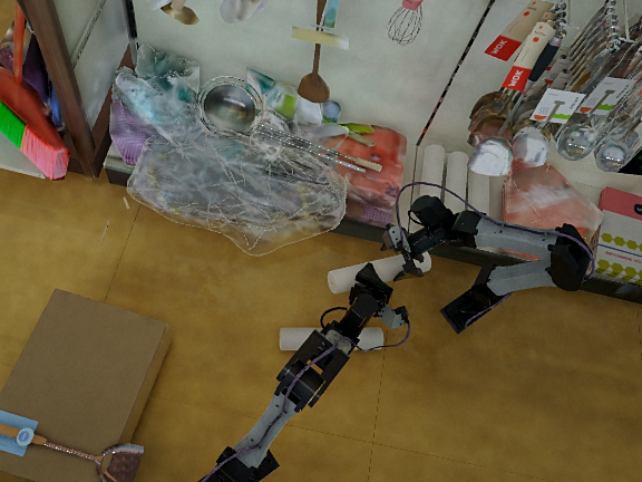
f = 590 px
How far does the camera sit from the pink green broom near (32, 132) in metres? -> ~1.60 meters
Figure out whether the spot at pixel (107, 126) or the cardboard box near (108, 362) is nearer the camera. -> the cardboard box near (108, 362)
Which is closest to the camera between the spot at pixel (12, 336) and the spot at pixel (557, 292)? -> the spot at pixel (12, 336)
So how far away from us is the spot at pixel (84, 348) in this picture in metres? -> ~1.44 meters
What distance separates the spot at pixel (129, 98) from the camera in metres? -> ~1.58 meters
